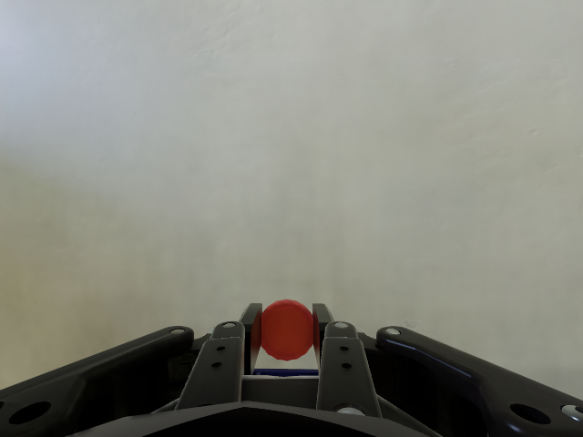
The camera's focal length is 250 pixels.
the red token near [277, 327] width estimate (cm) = 2.9
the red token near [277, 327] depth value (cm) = 13.9
